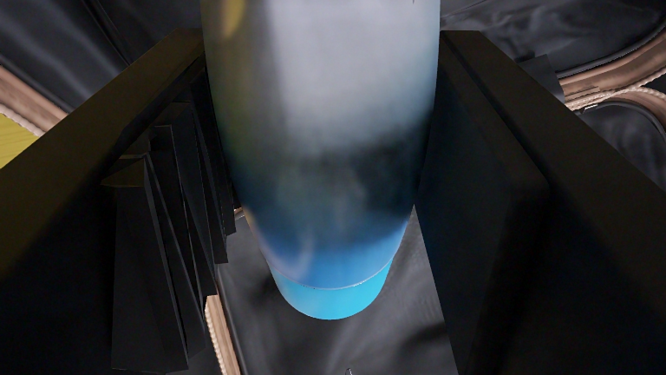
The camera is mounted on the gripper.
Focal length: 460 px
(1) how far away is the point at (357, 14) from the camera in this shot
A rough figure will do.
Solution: 3 cm
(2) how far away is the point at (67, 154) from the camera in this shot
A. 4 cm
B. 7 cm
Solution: A
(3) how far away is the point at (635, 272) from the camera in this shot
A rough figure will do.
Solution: 3 cm
